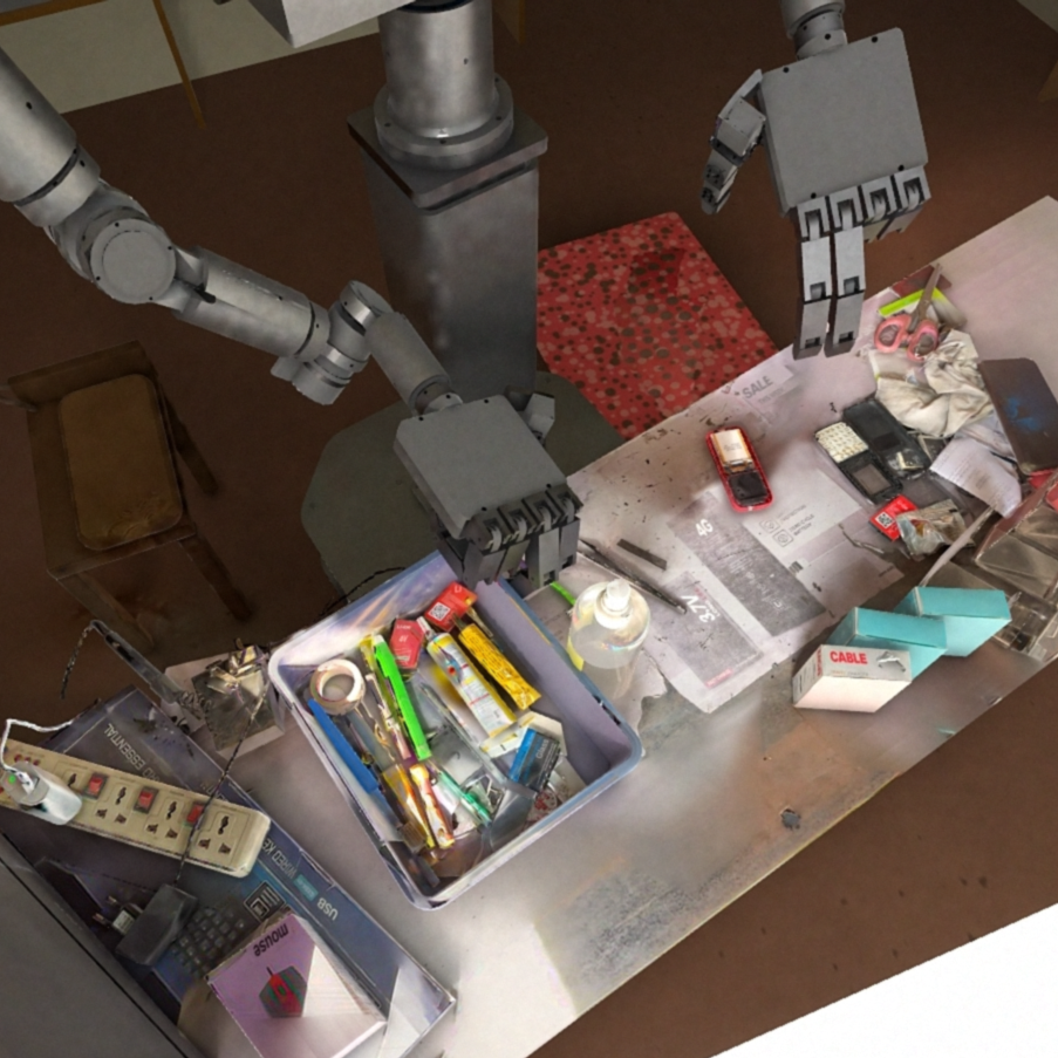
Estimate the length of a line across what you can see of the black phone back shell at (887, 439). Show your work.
Actual size ≈ 11.4 cm
Endpoints: (856, 404), (917, 474)
Size in pixels = √((917 − 856)² + (474 − 404)²) = 93 px
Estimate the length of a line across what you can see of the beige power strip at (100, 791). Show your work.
Actual size ≈ 5.8 cm
Endpoints: (89, 831), (108, 767)
Size in pixels = √((108 − 89)² + (831 − 767)²) = 67 px
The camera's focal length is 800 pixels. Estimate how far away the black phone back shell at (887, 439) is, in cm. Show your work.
Distance from the camera = focal length × actual size / size in pixels = 800 × 11.4 / 93 = 98.1 cm
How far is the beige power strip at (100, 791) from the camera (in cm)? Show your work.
Distance from the camera = focal length × actual size / size in pixels = 800 × 5.8 / 67 = 69.3 cm
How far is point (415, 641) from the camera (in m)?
0.831
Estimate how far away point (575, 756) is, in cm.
78.4
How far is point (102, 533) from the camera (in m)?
1.408
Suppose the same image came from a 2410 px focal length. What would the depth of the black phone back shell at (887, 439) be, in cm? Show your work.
Distance from the camera = focal length × actual size / size in pixels = 2410 × 11.4 / 93 = 295.4 cm
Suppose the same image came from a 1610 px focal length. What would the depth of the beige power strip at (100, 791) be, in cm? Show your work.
Distance from the camera = focal length × actual size / size in pixels = 1610 × 5.8 / 67 = 139.4 cm
